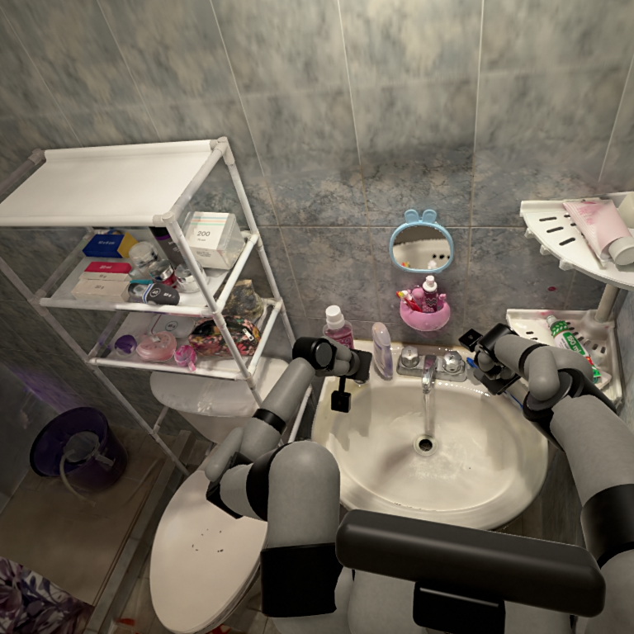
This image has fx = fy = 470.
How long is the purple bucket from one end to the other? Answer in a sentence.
The actual length of the purple bucket is close to 38.6 cm.
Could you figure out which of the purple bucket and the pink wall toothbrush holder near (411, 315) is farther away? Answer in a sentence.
In terms of distance to the camera, between the purple bucket and the pink wall toothbrush holder near (411, 315) the larger belongs to the purple bucket.
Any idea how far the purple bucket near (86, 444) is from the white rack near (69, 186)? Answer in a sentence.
The purple bucket near (86, 444) and the white rack near (69, 186) are 138.6 cm apart.
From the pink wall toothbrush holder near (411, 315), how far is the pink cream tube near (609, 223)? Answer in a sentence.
Taking depth into account, the pink wall toothbrush holder near (411, 315) and the pink cream tube near (609, 223) are 44.8 cm apart.
